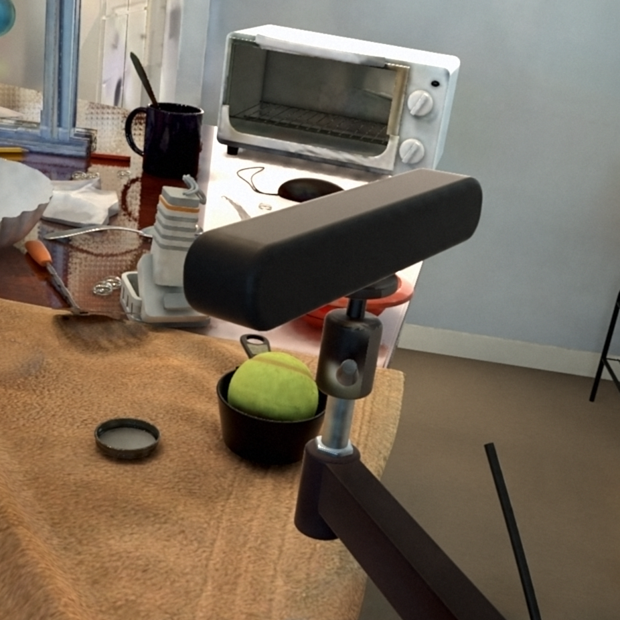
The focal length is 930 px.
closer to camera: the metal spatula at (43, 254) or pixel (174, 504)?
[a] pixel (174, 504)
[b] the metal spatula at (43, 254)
[a]
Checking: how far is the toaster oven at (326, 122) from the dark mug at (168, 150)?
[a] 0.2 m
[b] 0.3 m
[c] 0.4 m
[b]
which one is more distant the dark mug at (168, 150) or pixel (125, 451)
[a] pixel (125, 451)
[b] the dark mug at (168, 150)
[b]
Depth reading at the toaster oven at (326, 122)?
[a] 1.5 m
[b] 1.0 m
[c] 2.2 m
[a]
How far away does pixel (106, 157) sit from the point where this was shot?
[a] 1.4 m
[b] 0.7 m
[a]
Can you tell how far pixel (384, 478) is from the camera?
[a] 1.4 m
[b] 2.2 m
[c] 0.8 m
[b]
